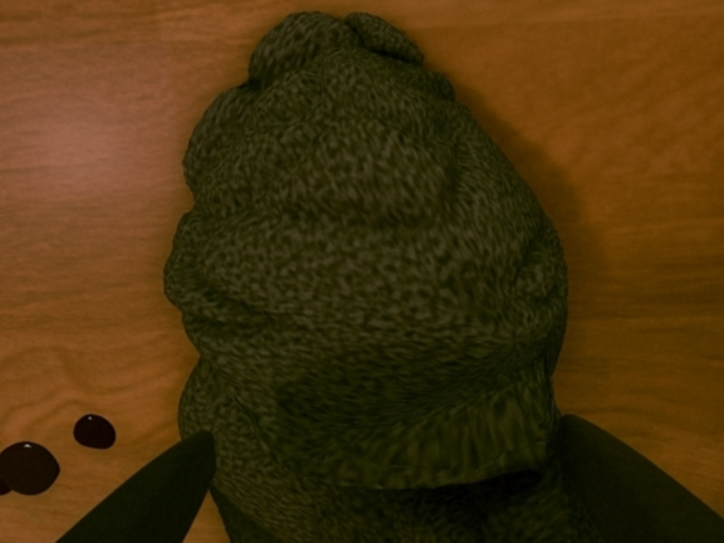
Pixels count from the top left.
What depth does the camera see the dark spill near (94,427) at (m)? 0.222
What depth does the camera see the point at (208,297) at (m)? 0.171
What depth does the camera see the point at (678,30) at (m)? 0.177
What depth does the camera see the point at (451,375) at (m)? 0.154
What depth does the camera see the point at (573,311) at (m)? 0.204
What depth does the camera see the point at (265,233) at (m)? 0.158
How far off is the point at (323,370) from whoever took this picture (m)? 0.159
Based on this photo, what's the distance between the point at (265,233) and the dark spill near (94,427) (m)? 0.126
